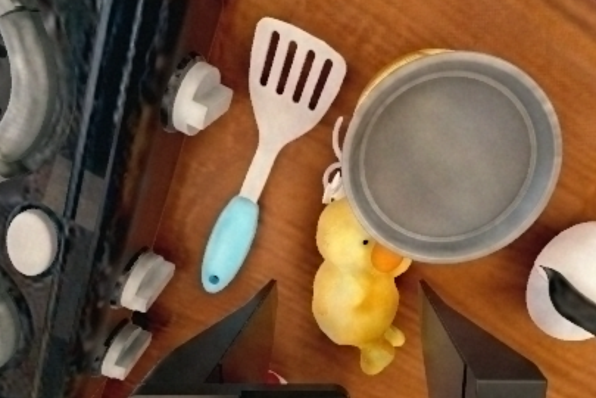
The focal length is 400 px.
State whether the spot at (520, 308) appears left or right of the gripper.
Easy: right.

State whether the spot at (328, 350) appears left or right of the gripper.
Easy: left.

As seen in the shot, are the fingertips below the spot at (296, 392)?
No.

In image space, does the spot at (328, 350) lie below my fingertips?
Yes.

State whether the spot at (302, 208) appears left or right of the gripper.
Easy: left.

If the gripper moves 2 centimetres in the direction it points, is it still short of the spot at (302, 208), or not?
no

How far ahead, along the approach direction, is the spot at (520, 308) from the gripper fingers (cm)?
That'd be 1.5 centimetres.

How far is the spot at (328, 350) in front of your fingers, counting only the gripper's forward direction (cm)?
Estimated 2.5 centimetres.

